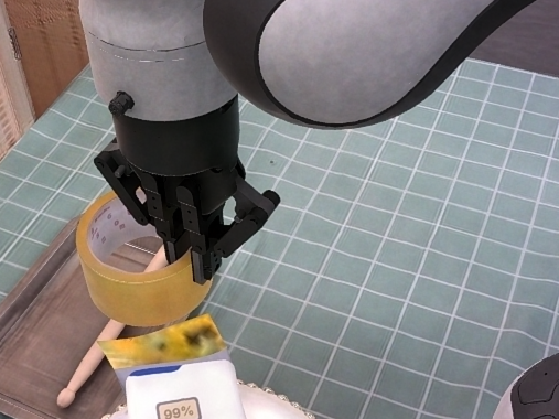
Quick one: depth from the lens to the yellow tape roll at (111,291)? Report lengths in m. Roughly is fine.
0.58m

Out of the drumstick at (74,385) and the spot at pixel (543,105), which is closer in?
the drumstick at (74,385)

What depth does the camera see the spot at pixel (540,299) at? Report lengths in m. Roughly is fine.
0.86m

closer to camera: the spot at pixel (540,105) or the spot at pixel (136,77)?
the spot at pixel (136,77)

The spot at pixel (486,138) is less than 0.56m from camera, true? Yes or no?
no

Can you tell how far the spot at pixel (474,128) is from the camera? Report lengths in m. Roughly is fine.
1.06m

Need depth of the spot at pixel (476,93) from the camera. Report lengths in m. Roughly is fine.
1.10m

